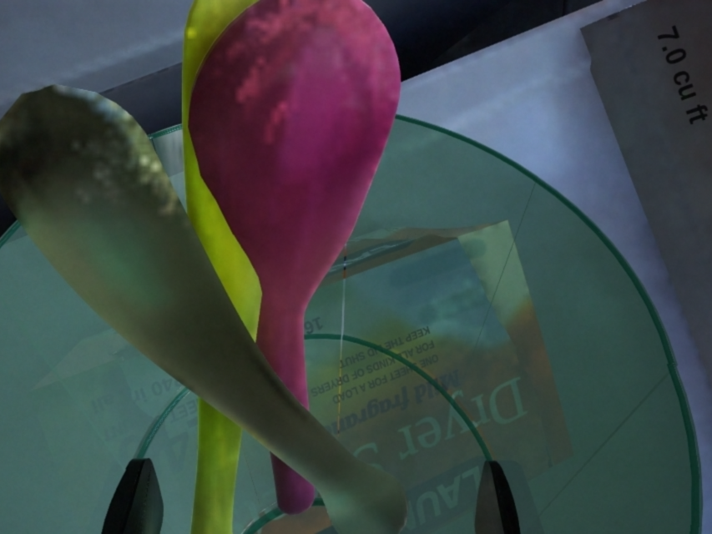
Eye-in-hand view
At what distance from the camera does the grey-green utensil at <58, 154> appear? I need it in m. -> 0.066 m.
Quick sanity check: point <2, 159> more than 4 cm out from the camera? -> Yep
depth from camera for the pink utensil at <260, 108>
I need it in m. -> 0.076 m from the camera.
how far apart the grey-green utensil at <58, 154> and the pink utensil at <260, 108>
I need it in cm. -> Roughly 2.6 cm.
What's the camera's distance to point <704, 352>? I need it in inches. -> About 16.6 in.
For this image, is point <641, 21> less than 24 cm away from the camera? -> Nope
